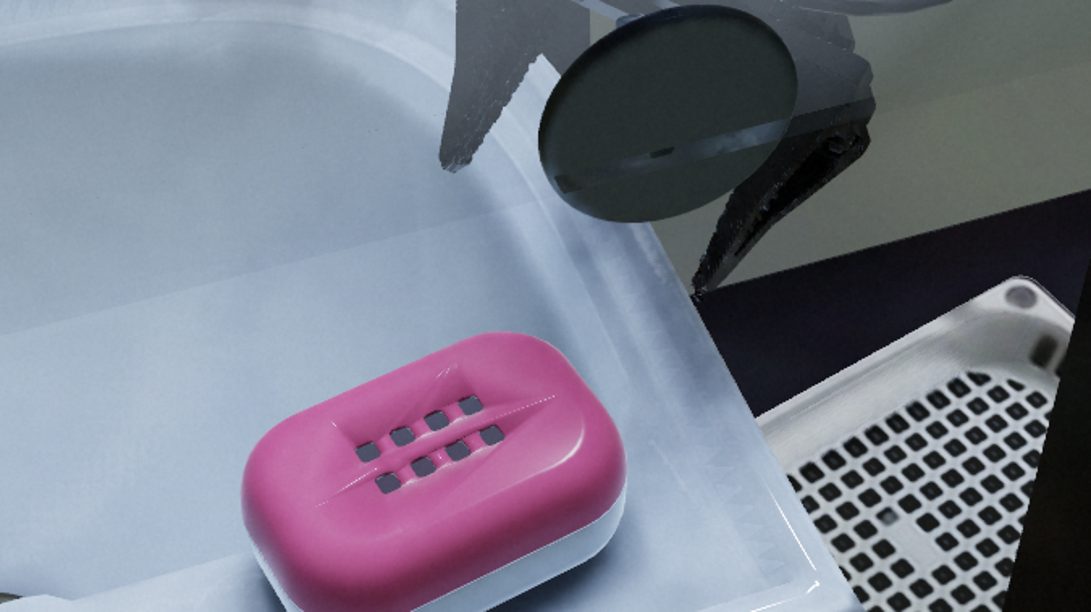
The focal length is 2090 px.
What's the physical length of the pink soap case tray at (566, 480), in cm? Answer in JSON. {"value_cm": 11}
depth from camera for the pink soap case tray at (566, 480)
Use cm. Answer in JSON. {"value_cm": 64}
